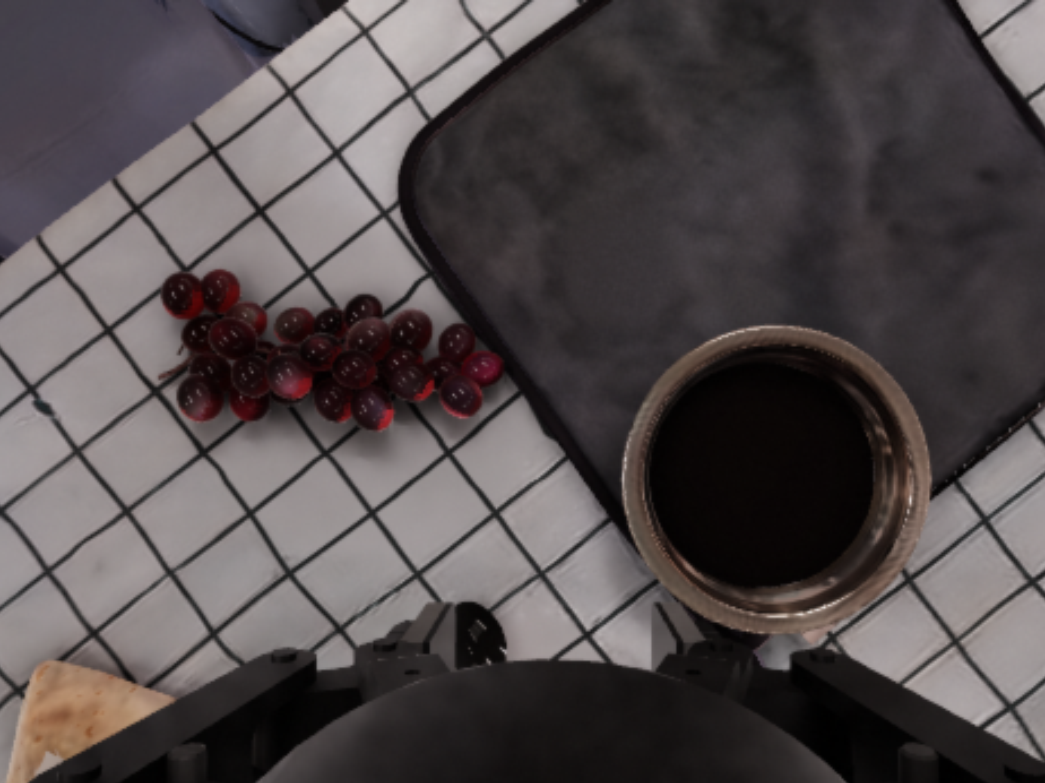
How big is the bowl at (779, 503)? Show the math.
Actual size ≈ 13.4 cm
Opposite edges: (622, 479), (931, 479)
Size in pixels = 931 - 622 = 309 px
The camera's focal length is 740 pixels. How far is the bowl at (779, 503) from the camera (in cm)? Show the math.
Depth = focal length × actual size / size in pixels = 740 × 13.4 / 309 = 32.1 cm
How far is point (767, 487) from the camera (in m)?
0.347
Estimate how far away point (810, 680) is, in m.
0.137
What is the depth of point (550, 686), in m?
0.060
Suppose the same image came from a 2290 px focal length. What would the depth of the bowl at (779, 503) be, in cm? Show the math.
Depth = focal length × actual size / size in pixels = 2290 × 13.4 / 309 = 99.3 cm
